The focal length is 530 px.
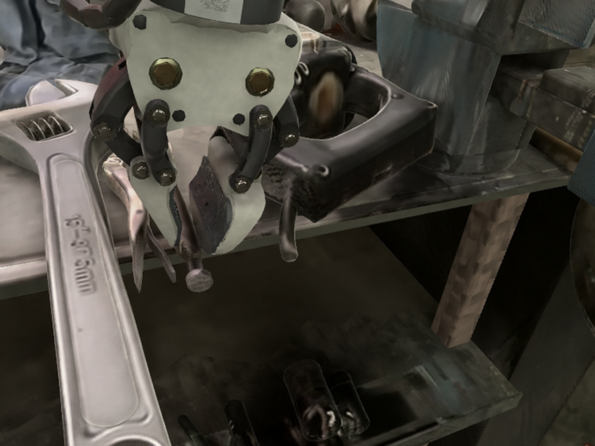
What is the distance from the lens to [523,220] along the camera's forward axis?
68.6 cm

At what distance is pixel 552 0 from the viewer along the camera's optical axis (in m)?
0.28

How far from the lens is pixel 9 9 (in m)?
0.47

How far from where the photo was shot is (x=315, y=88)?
1.209 feet

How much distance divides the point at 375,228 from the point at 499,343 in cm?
33.8

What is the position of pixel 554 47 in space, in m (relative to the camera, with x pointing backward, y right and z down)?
(-0.337, 0.164, -0.112)

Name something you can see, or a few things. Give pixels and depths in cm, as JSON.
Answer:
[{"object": "silver adjustable wrench", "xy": [106, 344], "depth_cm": 22.7}]

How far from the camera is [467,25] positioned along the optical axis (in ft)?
1.11

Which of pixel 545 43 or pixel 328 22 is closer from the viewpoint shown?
pixel 545 43

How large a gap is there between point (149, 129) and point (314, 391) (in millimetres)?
439

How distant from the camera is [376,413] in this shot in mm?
622

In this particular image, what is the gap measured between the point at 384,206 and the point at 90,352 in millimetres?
207

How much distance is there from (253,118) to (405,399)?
511 mm

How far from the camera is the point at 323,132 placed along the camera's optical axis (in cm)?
39.7

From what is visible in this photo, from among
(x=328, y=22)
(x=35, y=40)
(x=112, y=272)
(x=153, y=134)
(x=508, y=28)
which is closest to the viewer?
(x=153, y=134)

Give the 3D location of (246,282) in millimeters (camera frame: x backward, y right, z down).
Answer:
(-785, -75, 88)

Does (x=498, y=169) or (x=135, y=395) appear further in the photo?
(x=498, y=169)

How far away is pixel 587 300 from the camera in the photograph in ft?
1.84
